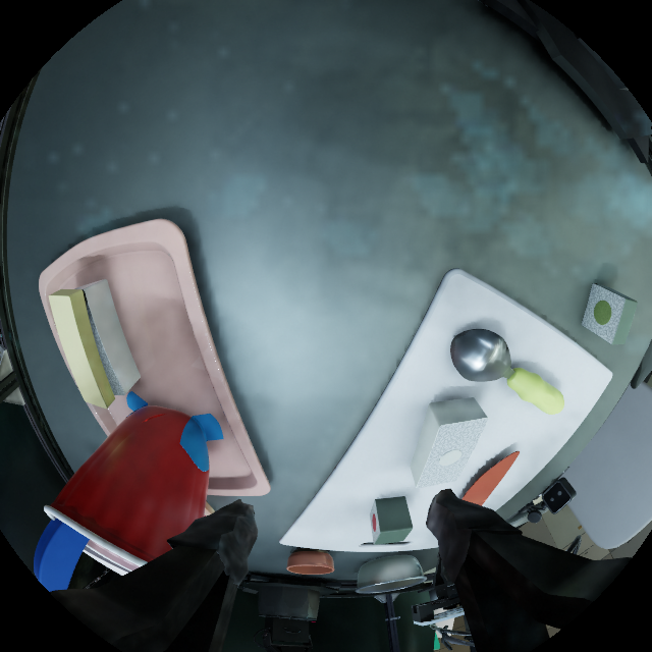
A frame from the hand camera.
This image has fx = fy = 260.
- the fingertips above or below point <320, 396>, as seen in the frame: below
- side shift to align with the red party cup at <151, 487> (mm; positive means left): 93
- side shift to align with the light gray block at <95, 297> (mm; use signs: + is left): 138
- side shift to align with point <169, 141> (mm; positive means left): 86
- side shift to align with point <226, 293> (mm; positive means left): 58
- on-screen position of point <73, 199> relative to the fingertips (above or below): above
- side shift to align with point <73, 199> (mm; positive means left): 168
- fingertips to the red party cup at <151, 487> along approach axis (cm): 1.6
